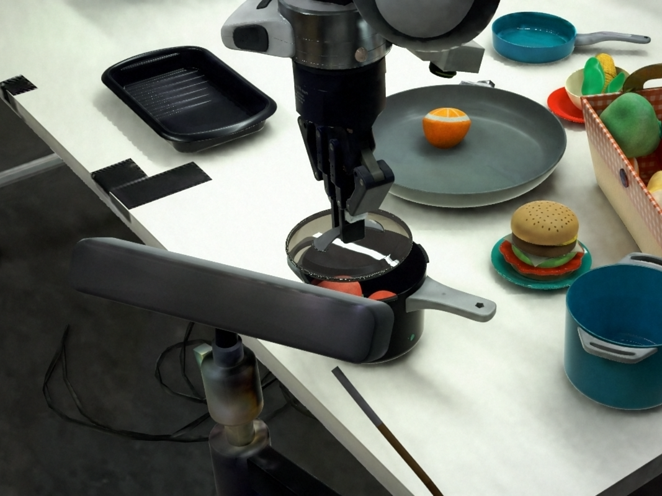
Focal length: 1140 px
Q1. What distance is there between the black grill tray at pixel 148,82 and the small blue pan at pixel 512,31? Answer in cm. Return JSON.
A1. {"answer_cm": 50.8}

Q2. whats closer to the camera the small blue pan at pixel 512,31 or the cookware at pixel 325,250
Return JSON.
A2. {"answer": "cookware"}

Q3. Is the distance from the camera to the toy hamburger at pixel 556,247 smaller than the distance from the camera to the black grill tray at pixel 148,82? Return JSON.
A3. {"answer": true}

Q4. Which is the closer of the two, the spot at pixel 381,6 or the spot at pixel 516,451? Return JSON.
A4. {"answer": "spot at pixel 381,6"}

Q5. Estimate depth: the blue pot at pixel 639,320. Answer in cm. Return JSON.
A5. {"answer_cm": 104.5}

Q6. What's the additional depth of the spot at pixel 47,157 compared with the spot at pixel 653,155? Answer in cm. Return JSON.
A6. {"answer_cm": 122.6}

